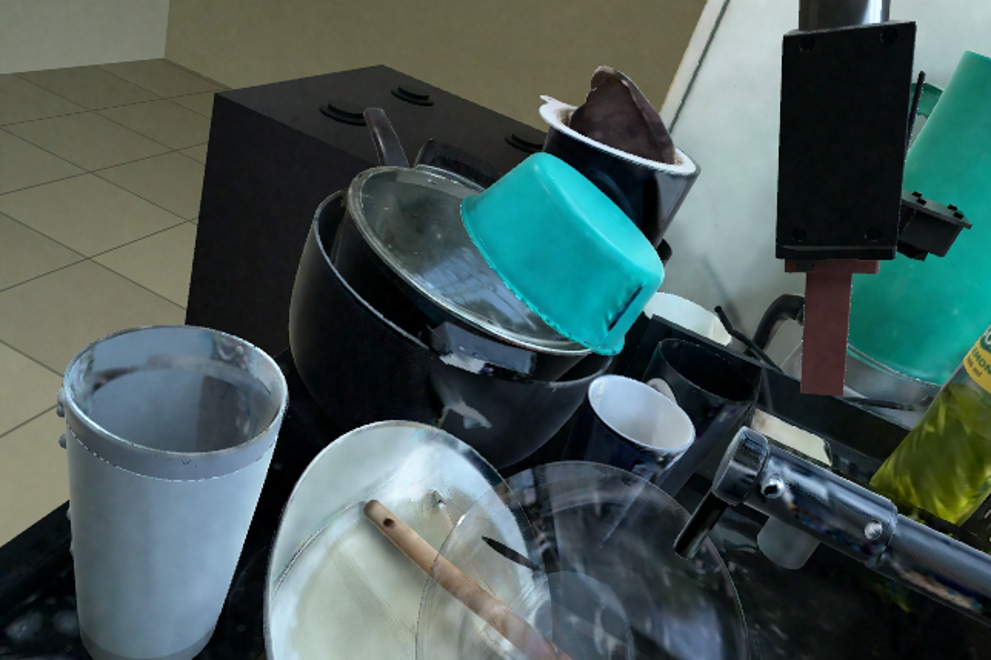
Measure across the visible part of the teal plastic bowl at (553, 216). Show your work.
Physical size ≈ 14.6 cm
Edge pixels: (497, 180), (635, 318)
Apparent size = √((635 − 497)² + (318 − 180)²) = 195 px
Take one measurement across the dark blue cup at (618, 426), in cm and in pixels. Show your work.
Physical size ≈ 7.6 cm
Edge pixels: (577, 413), (686, 449)
Apparent size = √((686 − 577)² + (449 − 413)²) = 115 px
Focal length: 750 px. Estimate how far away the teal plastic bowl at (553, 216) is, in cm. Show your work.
Distance = focal length × physical size / apparent size = 750 × 14.6 / 195 = 56.2 cm
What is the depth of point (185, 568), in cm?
34.1
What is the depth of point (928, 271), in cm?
57.6
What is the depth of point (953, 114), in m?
0.563
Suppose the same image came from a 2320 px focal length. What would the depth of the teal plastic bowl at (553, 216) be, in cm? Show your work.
Distance = focal length × physical size / apparent size = 2320 × 14.6 / 195 = 173.7 cm
